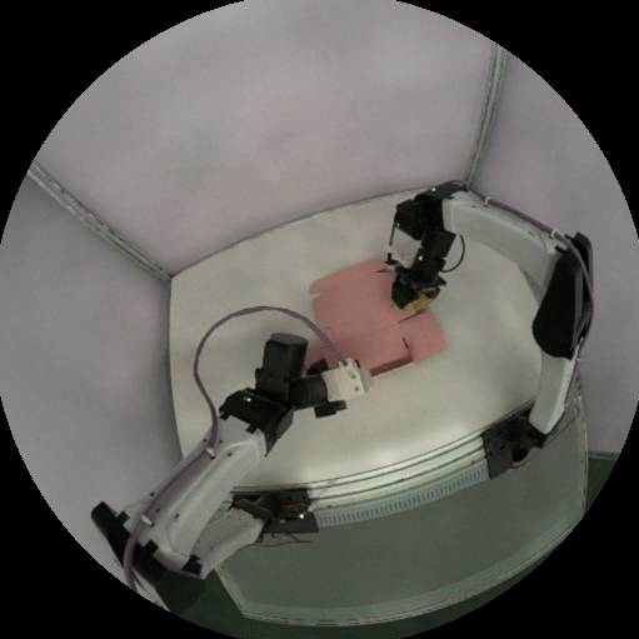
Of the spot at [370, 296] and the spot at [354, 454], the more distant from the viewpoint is the spot at [370, 296].
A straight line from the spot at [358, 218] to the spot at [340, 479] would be 69.6 centimetres long.
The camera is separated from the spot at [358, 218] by 62.5 centimetres.
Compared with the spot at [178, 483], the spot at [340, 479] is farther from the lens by 28.2 centimetres.
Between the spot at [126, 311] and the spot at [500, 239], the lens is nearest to the spot at [500, 239].
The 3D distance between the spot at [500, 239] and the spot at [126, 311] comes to 86.2 centimetres.
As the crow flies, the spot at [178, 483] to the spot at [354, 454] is 38.7 centimetres.
